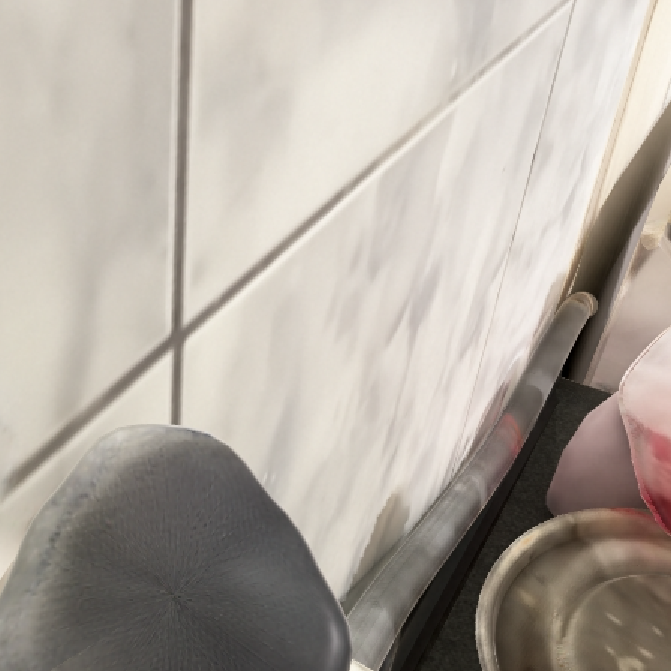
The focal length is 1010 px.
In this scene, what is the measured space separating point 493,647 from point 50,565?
0.415 m

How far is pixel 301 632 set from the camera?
111 millimetres

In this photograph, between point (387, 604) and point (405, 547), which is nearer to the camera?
point (387, 604)

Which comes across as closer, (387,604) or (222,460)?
(222,460)

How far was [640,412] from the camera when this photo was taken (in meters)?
0.594

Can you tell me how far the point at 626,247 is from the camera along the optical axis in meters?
1.569

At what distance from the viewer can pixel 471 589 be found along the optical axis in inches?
24.96

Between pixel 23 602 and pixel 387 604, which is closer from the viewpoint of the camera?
pixel 23 602

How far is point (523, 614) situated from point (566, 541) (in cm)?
6.4

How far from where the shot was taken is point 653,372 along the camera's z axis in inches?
24.03

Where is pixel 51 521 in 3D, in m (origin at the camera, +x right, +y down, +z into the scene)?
(-0.033, 0.022, 0.113)

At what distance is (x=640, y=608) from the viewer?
1.748 ft

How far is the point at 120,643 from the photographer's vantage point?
4.24 inches

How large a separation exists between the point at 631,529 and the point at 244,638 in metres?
0.513

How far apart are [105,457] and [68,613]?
0.062ft

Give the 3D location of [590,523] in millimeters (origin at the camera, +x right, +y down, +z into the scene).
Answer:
(140, 106, 578)

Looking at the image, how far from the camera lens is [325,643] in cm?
11.1

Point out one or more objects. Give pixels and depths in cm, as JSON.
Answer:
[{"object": "grey hose", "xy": [457, 508], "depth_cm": 57.3}]
